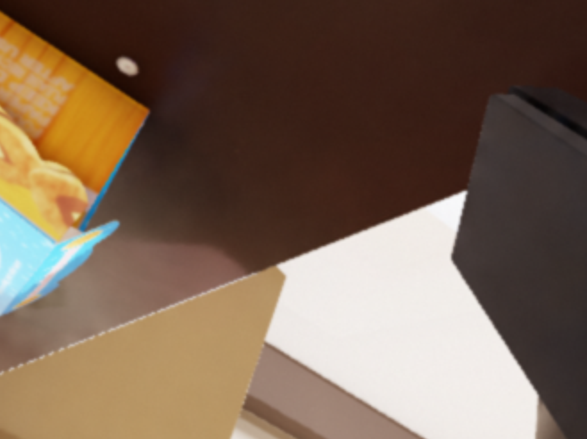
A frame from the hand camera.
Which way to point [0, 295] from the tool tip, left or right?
left
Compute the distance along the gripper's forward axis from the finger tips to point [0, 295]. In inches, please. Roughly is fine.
approximately 7 inches
